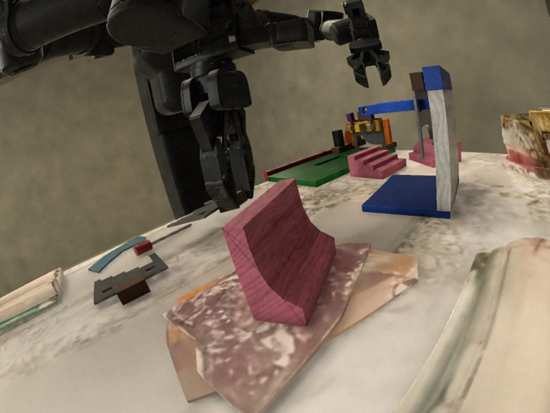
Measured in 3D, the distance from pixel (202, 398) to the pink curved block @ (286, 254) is 109 mm.
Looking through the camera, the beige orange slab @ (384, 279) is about 183 mm away.
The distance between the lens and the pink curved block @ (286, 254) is 180 mm.
